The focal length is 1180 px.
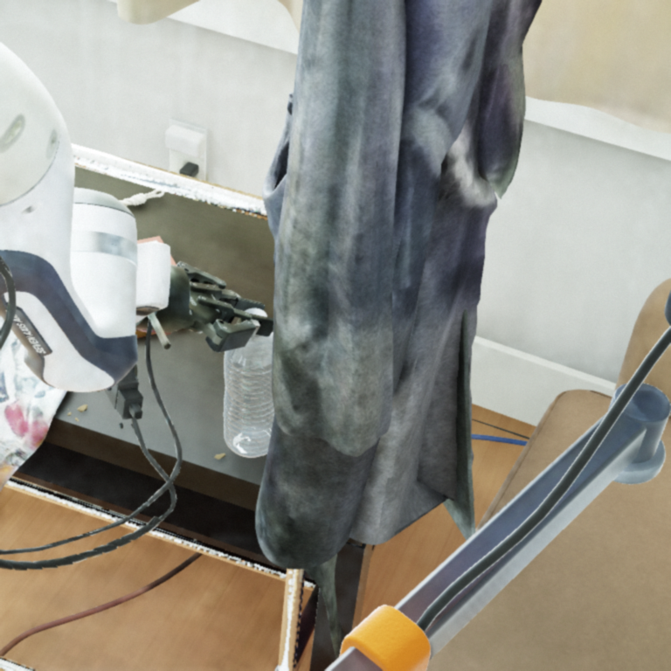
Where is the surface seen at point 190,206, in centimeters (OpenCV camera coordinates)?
(-22.4, -20.0, 183.1)

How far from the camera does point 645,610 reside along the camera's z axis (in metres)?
1.317

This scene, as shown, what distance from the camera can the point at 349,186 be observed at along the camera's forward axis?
0.803 metres

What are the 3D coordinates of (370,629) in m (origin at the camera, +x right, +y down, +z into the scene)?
(0.011, 0.092, 0.372)

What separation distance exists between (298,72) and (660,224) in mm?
1188

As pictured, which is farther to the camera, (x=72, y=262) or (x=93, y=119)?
(x=93, y=119)

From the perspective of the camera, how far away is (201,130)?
2093 millimetres

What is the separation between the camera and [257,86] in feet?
6.568

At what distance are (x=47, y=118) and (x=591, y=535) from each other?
33.98 inches

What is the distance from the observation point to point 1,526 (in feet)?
6.252

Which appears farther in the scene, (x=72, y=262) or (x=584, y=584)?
(x=584, y=584)

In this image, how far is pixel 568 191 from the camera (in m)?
1.878

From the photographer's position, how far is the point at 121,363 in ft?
3.421

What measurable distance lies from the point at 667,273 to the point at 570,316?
0.643ft

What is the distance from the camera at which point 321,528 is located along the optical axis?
112.6 centimetres

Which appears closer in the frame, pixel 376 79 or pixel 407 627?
pixel 407 627

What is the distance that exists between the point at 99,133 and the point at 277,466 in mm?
1284
